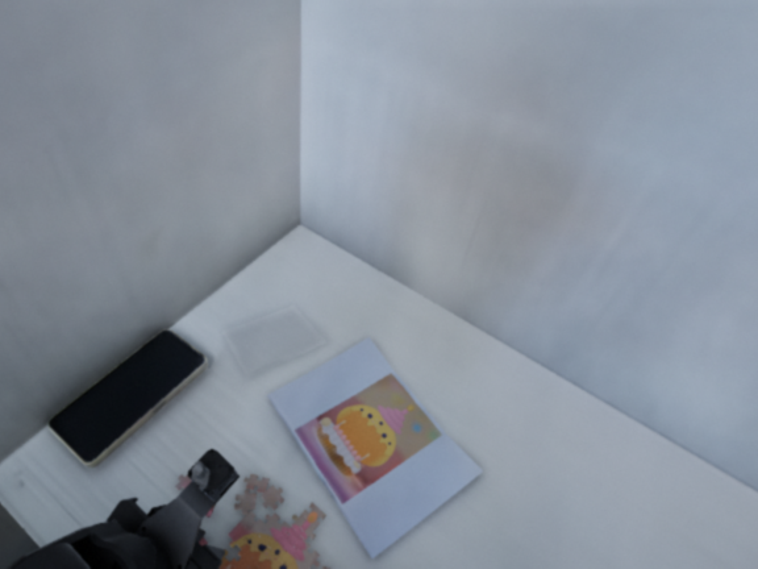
the translucent plastic sheet at (265, 348) size along longest axis - 4.1 inches
camera-to-black smartphone distance - 22.5 inches
measured depth of the translucent plastic sheet at (265, 348) - 25.0 inches
